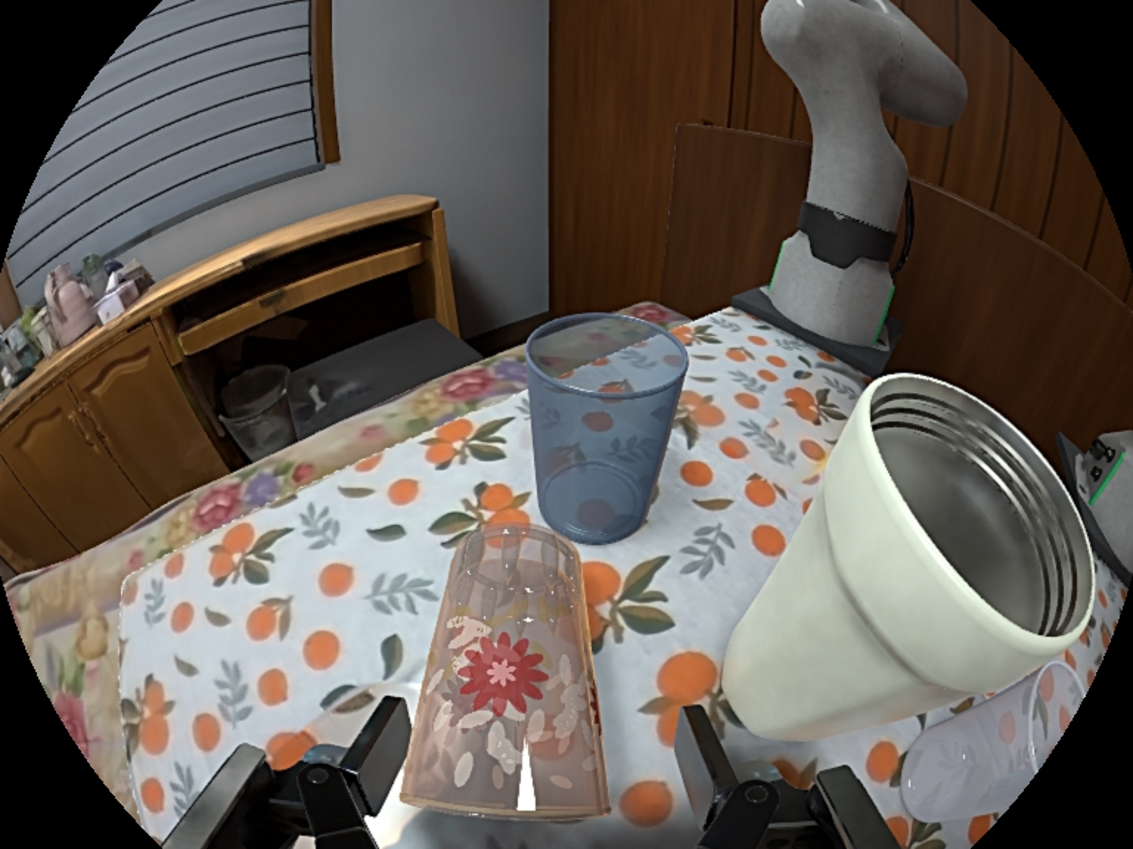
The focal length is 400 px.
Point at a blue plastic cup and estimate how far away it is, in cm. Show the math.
Location: (583, 376)
Endpoints: (607, 314), (607, 543)
Span in pixels = 543 - 314 = 229 px
Actual span ≈ 11.3 cm
Depth = focal length × actual span / span in pixels = 400 × 11.3 / 229 = 19.7 cm
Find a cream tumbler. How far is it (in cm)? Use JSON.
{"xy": [978, 582], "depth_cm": 7.5}
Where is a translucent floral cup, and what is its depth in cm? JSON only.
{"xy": [497, 674], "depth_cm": 9.8}
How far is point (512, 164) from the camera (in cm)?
151.8
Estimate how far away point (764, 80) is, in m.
0.768
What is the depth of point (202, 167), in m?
0.795
